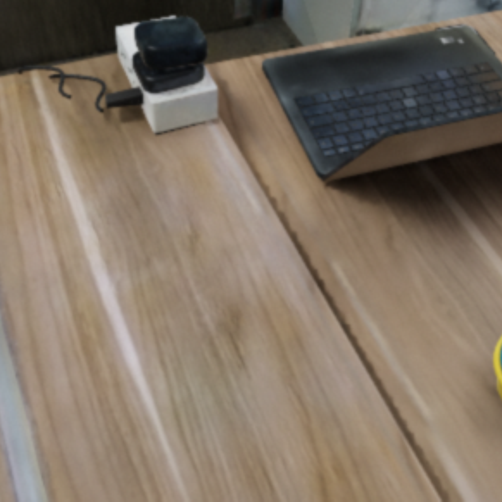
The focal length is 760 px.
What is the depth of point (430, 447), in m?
0.649
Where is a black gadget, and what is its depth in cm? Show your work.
Pixel: (145, 76)
Opposite edges: (134, 71), (200, 81)
Size in the image = √((200 − 134)² + (81 − 71)²) = 67 px
Real size ≈ 6.6 cm
Distance from the camera = focal length × real size ÷ size in the image = 760 × 6.6 ÷ 67 = 74.9 cm
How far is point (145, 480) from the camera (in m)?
0.560
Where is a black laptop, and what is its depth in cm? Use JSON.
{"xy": [442, 97], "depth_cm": 95.6}
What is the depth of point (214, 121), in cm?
83.3
